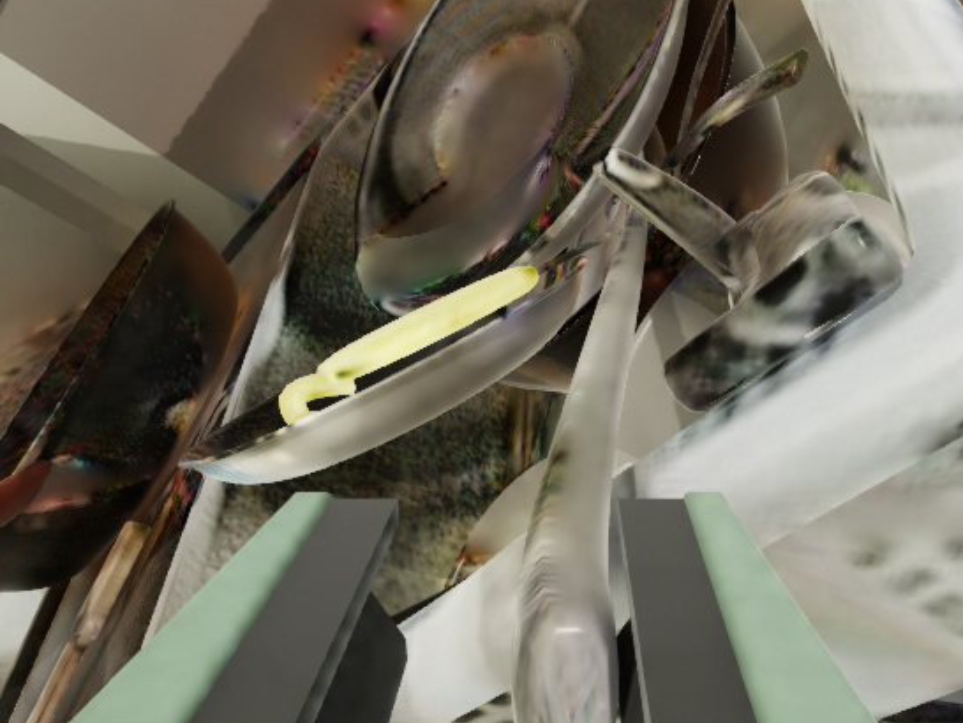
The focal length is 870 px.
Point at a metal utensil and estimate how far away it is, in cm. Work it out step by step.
Location: (674, 203)
Opposite edges: (664, 232), (700, 195)
Size in the image = sqrt((700 - 664)**2 + (232 - 195)**2) = 52 px
Physical size ~ 1.7 cm
Distance from the camera = focal length * physical size / size in the image = 870 * 1.7 / 52 = 28.4 cm
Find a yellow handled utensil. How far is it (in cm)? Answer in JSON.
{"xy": [415, 334], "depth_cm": 31.5}
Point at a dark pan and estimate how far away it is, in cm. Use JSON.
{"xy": [62, 450], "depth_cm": 46.9}
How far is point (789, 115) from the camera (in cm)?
48.9
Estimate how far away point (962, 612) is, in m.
0.217
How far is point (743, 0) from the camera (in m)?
0.510
